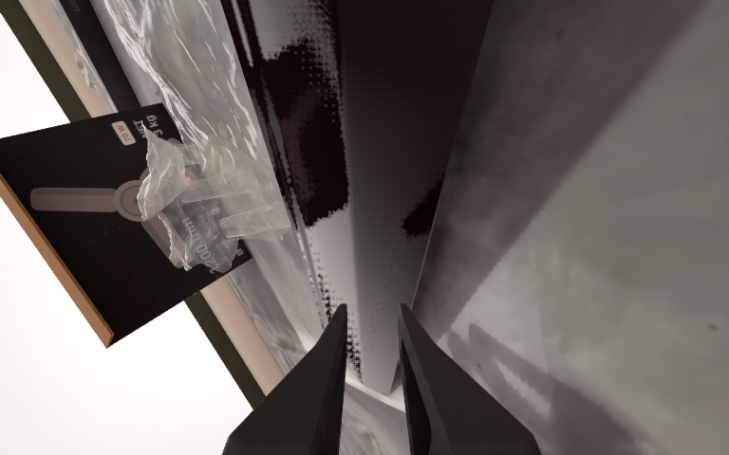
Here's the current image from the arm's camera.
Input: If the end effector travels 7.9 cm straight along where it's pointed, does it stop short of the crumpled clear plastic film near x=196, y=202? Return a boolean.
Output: true
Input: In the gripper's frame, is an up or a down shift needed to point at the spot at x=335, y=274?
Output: down
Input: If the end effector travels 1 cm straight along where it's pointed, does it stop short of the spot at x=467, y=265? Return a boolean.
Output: true
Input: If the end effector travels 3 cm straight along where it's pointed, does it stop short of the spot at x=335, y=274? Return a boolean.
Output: true
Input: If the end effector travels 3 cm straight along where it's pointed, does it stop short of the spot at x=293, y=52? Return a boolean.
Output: false
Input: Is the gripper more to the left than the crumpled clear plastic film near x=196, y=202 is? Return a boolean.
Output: false
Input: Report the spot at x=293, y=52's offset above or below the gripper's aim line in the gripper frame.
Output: 10.2 cm up
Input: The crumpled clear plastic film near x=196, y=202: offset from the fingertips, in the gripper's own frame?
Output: 14.3 cm to the left, 1.6 cm down, 13.8 cm forward
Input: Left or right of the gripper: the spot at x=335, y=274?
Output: left
